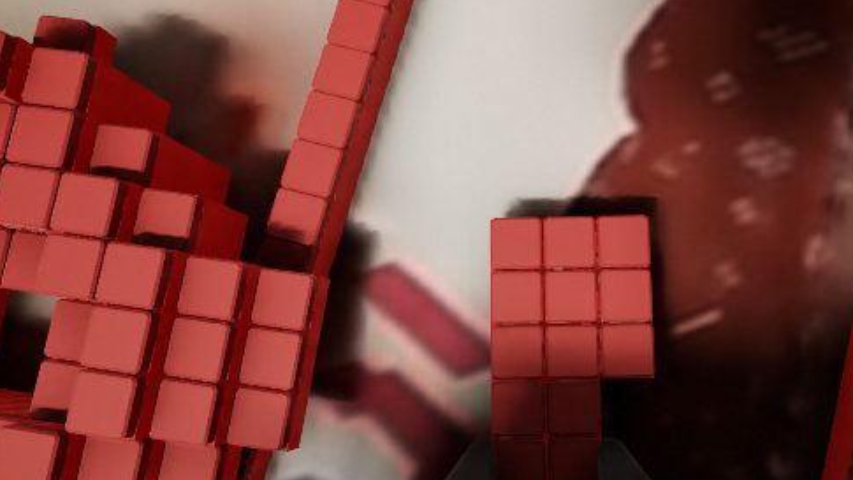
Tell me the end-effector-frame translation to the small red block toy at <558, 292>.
right: 1 millimeter / up: 25 millimeters / forward: 6 millimeters
